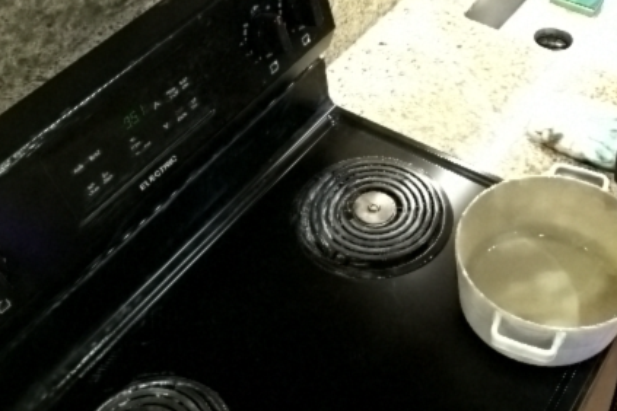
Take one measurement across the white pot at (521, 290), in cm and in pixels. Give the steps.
True size: about 25.5 cm
Edge pixels: (524, 176), (585, 359)
Size in the image = sqrt((585 - 524)^2 + (359 - 176)^2) = 193 px
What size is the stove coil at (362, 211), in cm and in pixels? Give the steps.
True size: about 19.1 cm
Edge pixels: (309, 220), (439, 200)
Size in the image = sqrt((439 - 309)^2 + (220 - 200)^2) = 132 px
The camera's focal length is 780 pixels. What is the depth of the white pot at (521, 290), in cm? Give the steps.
Distance = focal length * true size / size in the image = 780 * 25.5 / 193 = 103.1 cm
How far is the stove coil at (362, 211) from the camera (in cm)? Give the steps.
Distance = focal length * true size / size in the image = 780 * 19.1 / 132 = 112.9 cm
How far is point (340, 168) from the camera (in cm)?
118.4
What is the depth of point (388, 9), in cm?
151.7
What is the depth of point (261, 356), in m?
0.99
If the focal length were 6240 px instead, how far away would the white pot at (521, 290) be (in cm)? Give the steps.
Distance = focal length * true size / size in the image = 6240 * 25.5 / 193 = 824.5 cm
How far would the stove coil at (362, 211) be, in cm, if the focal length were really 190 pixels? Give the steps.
Distance = focal length * true size / size in the image = 190 * 19.1 / 132 = 27.5 cm
